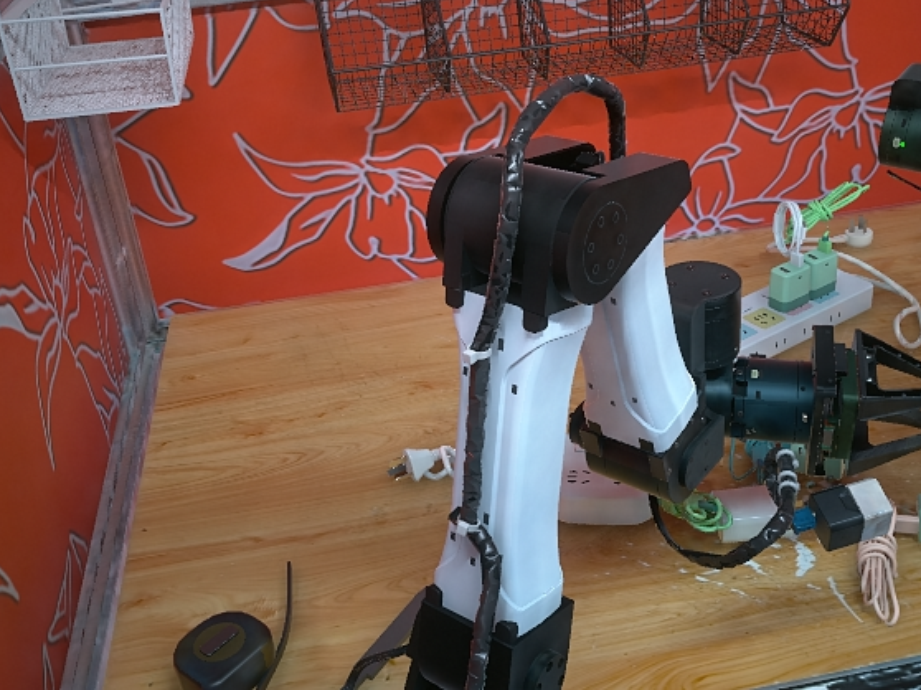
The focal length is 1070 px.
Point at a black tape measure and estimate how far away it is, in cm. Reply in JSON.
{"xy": [197, 659], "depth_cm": 77.5}
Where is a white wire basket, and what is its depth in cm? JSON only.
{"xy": [63, 65], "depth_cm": 89.0}
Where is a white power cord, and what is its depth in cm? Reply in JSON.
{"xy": [898, 289], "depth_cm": 117.2}
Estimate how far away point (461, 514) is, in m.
0.580
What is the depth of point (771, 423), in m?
0.757
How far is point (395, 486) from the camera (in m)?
0.986
